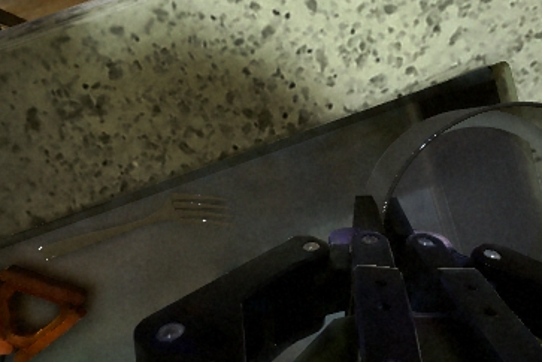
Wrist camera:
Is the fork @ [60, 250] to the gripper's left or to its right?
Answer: left
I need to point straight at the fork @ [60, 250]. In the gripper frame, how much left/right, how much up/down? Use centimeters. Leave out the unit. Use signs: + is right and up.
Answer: -23.9, -10.1
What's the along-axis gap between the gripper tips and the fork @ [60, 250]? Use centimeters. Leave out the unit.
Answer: 15.1
